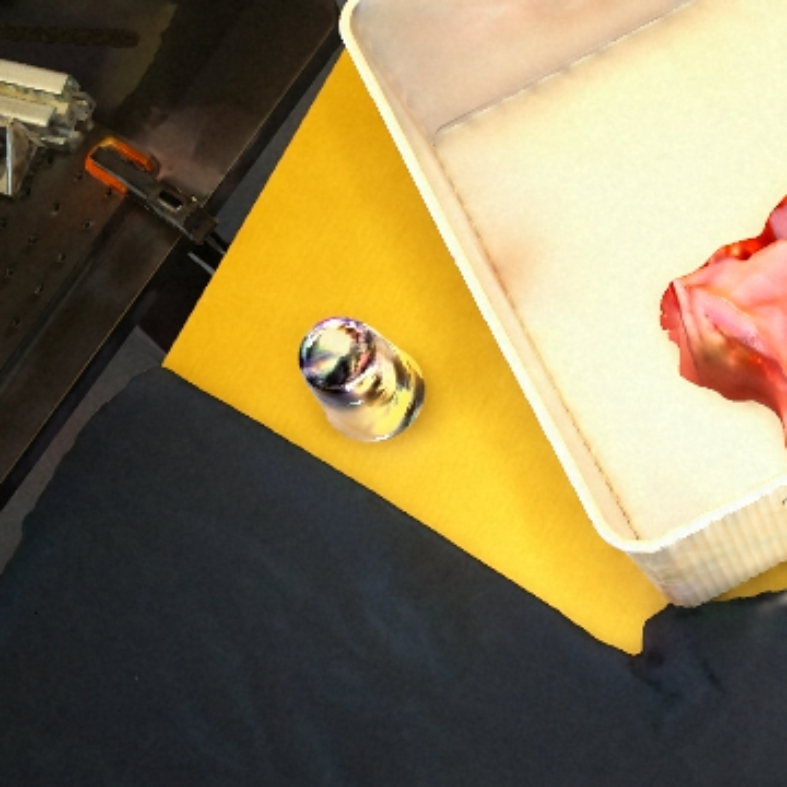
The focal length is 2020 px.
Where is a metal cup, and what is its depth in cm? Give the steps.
Location: (333, 357)
Edge pixels: (324, 412), (393, 344)
Size in the image = √((393 − 324)² + (412 − 344)²) = 97 px
Real size ≈ 5.8 cm
Depth = focal length × real size ÷ size in the image = 2020 × 5.8 ÷ 97 = 120.8 cm
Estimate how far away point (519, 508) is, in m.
1.203
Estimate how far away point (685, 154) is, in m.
1.254
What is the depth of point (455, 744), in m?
1.155
